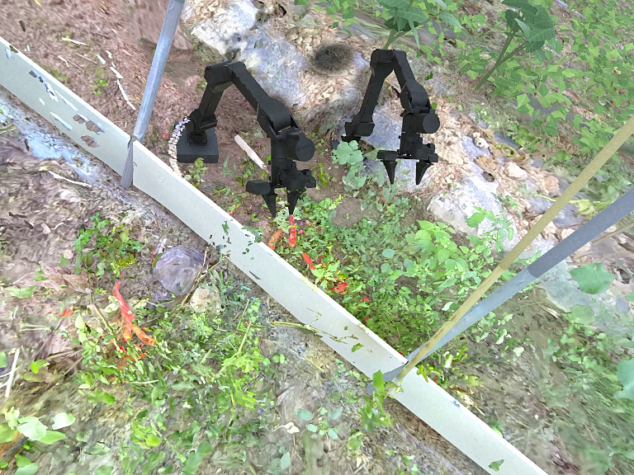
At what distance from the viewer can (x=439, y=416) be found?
4.354 feet

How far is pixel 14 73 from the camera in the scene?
1.368 m

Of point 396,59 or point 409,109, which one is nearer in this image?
point 409,109

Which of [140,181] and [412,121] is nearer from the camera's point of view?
[412,121]

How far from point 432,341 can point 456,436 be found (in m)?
0.427

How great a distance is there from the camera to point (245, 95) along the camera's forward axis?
1136 mm

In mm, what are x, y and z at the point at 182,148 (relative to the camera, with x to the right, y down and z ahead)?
(-459, -304, 1526)

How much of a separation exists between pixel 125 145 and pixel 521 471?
1468mm

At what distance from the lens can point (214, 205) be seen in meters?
1.262

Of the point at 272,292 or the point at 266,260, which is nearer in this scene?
the point at 266,260

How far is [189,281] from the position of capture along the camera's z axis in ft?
4.178

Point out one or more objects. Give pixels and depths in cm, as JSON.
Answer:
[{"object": "grey post", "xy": [162, 53], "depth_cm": 108.5}, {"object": "wooden stake", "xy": [489, 282], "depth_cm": 97.3}]

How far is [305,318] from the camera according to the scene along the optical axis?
4.551 ft

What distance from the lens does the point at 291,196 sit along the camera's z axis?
47.21 inches

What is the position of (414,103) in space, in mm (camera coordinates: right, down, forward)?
(284, -389, 1303)

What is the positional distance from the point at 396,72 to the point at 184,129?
2.431ft

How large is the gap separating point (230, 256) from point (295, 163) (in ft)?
1.344

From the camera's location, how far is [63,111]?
1.363 m
